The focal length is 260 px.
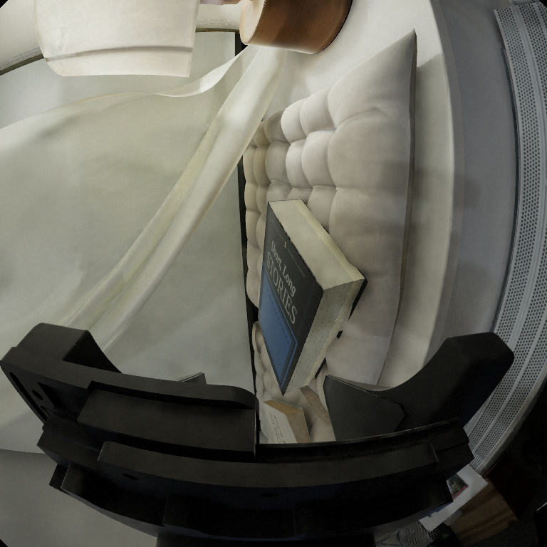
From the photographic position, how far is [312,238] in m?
0.246

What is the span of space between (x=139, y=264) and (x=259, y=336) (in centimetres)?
37.5

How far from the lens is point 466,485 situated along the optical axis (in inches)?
11.67

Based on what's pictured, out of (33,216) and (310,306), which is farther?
(33,216)

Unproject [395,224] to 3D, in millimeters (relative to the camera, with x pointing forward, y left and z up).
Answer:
(193, -98, 39)

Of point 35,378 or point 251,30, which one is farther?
point 251,30

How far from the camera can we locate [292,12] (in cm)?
19.7

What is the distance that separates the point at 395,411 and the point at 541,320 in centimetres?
35.7

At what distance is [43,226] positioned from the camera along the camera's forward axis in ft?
1.129

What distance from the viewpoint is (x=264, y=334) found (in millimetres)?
393

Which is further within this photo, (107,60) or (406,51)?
(107,60)

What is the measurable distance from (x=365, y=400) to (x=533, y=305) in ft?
1.141

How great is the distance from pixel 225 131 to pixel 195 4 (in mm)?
171

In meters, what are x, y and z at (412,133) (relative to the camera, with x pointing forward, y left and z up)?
(0.170, -0.111, 0.112)

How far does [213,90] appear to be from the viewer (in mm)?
404

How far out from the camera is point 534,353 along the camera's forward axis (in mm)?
225

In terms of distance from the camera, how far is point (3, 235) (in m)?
0.313
